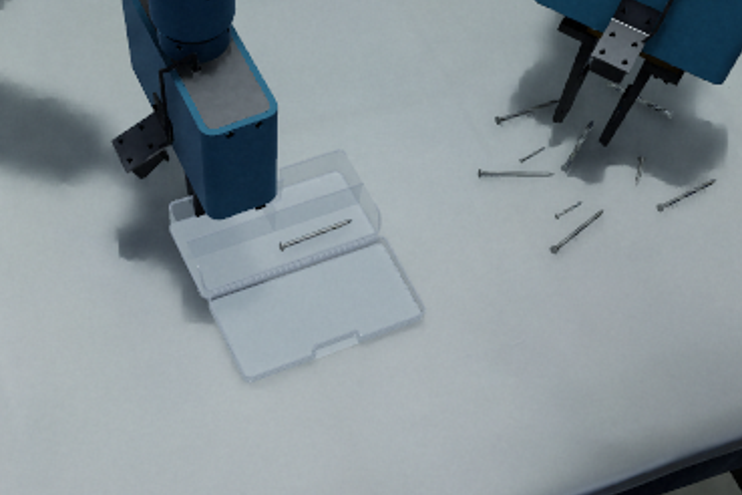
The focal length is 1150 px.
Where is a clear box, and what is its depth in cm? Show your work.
Position in the image: (304, 312)
Edges: (201, 296), (379, 229)
Apparent span = √((379 - 201)² + (296 - 229)²) = 190 px
Physical span ≈ 13.5 cm
Depth = focal length × physical span / apparent span = 1150 × 13.5 / 190 = 81.7 cm
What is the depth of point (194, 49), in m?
0.642
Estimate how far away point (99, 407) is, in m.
0.739
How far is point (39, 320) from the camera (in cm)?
76.6
